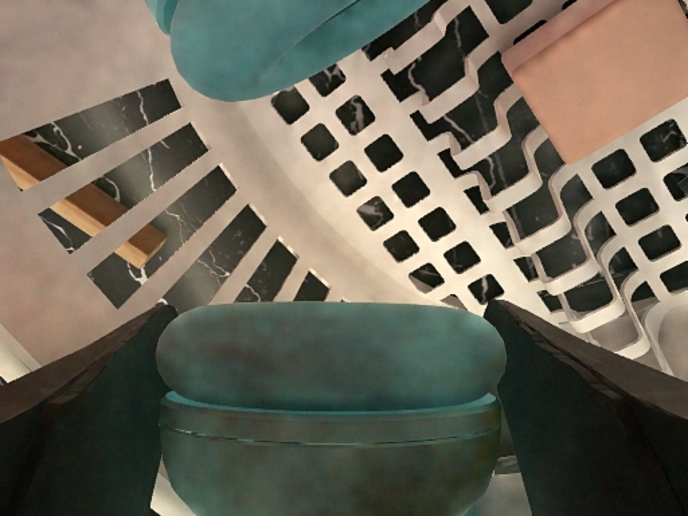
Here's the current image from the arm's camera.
Can you see whether the white plastic basket at [43, 88] or the spot at pixel [243, 281] is farther from the camera?
(A) the white plastic basket at [43, 88] (B) the spot at pixel [243, 281]
Answer: (B)
how far away is the spot at pixel [346, 456] from the camera in this shot
(A) 48 mm (B) 24 mm (C) 93 mm
Answer: (C)
Give me the depth of the spot at pixel [348, 126].
(A) 553 mm (B) 274 mm
Answer: (B)
How far away from the viewer does the spot at pixel [422, 410] sit?
(A) 59 mm (B) 101 mm
Answer: (B)
From the camera, how far is the spot at pixel [211, 140]?
(A) 254 mm (B) 93 mm (C) 154 mm (D) 57 mm
Answer: (A)
Which has the larger depth value, the spot at pixel [277, 139] or the spot at pixel [516, 499]?
(A) the spot at pixel [516, 499] (B) the spot at pixel [277, 139]
Answer: (B)
